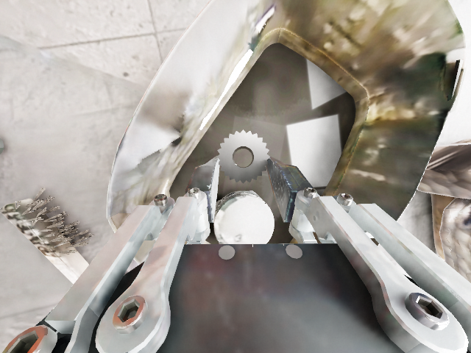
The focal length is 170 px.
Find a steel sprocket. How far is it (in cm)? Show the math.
Position in the image: (233, 147)
Endpoints: (236, 130), (250, 181)
Span in the image = √((250 - 236)² + (181 - 130)²) = 53 px
True span ≈ 3.8 cm
Depth = focal length · true span / span in the image = 170 · 3.8 / 53 = 12.2 cm
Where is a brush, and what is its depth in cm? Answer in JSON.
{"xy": [41, 232], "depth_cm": 18.6}
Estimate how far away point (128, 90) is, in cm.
19.6
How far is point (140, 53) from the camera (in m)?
0.193
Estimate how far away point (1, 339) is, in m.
0.213
